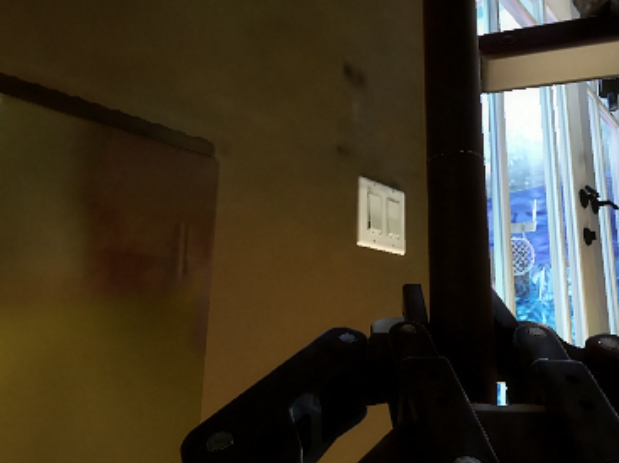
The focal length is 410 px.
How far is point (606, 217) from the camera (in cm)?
167.1
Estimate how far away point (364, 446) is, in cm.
61.2
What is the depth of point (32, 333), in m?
0.352
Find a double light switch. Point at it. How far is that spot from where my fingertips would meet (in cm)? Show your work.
Where the fingertips would meet: at (447, 307), depth ≈ 16.9 cm
Double light switch: at (362, 239), depth ≈ 65.5 cm
Forward = object depth - fingertip depth = 65.5 - 16.9 = 48.6 cm
Right of the fingertips ≈ -2.9 cm
Down from the fingertips ≈ -4.6 cm
Total distance = √(forward² + right² + down²) = √(48.6² + (-2.9)² + (-4.6)²) = 48.9 cm
